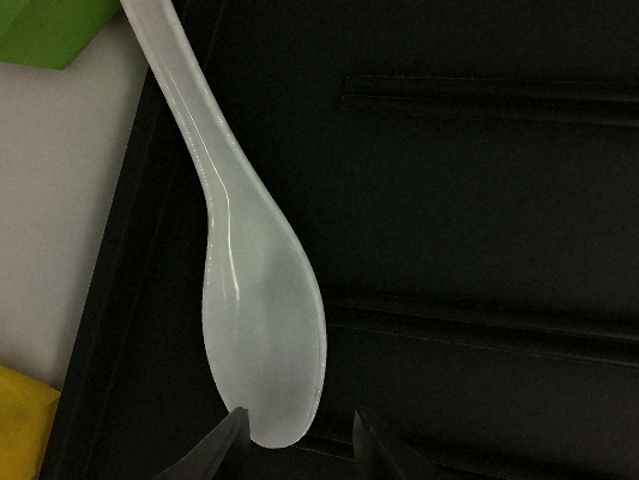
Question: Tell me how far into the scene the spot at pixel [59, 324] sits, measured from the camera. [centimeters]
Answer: 19.0 cm.

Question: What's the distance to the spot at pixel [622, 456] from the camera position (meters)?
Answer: I'd say 0.159 m.

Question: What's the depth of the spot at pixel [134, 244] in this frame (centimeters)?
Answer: 16.7 cm.

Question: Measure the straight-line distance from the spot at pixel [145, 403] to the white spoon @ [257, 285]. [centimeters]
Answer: Looks like 6.5 cm.

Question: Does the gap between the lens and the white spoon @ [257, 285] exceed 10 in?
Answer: no

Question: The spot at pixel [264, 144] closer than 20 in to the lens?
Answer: yes

